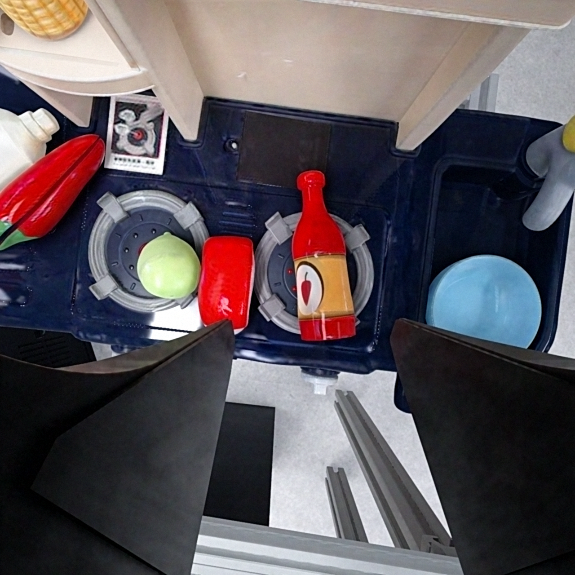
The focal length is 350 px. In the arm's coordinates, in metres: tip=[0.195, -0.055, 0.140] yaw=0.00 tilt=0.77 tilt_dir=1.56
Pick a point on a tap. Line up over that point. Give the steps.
Tap: pixel (558, 165)
Going straight down, the gripper lands at: (300, 311)
Error right in the image ≈ 0.145 m
Error up in the image ≈ 0.083 m
Image right, in the arm's axes = (cos(yaw), sin(yaw)) = (cos(0.00), sin(0.00)) = (1.000, 0.000)
Image up, in the arm's axes = (-sin(yaw), cos(yaw)) = (0.000, 1.000)
Move = error right · image right + error up · image up = 0.145 · (1.000, 0.000) + 0.083 · (0.000, 1.000) = (0.145, 0.083) m
Goal = tip + move = (0.195, -0.055) + (0.145, 0.083) = (0.340, 0.028) m
Distance to move = √(0.145² + 0.083²) = 0.167 m
Lined up before moving (within 0.02 m)? 0.167 ≥ 0.02, so no
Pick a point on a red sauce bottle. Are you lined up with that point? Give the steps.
Red sauce bottle: pixel (330, 274)
Going straight down, the gripper lands at: (300, 311)
Error right in the image ≈ 0.016 m
Error up in the image ≈ 0.021 m
Image right, in the arm's axes = (cos(yaw), sin(yaw)) = (cos(0.00), sin(0.00)) = (1.000, 0.000)
Image up, in the arm's axes = (-sin(yaw), cos(yaw)) = (0.000, 1.000)
Move = error right · image right + error up · image up = 0.016 · (1.000, 0.000) + 0.021 · (0.000, 1.000) = (0.016, 0.021) m
Goal = tip + move = (0.195, -0.055) + (0.016, 0.021) = (0.211, -0.034) m
Distance to move = √(0.016² + 0.021²) = 0.026 m
Lined up (within 0.02 m)? 0.026 ≥ 0.02, so no
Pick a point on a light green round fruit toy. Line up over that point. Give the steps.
Light green round fruit toy: pixel (175, 268)
Going straight down, the gripper lands at: (300, 311)
Error right in the image ≈ -0.069 m
Error up in the image ≈ 0.024 m
Image right, in the arm's axes = (cos(yaw), sin(yaw)) = (cos(0.00), sin(0.00)) = (1.000, 0.000)
Image up, in the arm's axes = (-sin(yaw), cos(yaw)) = (0.000, 1.000)
Move = error right · image right + error up · image up = -0.069 · (1.000, 0.000) + 0.024 · (0.000, 1.000) = (-0.069, 0.024) m
Goal = tip + move = (0.195, -0.055) + (-0.069, 0.024) = (0.126, -0.031) m
Distance to move = √((-0.069)² + 0.024²) = 0.073 m
Lined up before moving (within 0.02 m)? 0.073 ≥ 0.02, so no
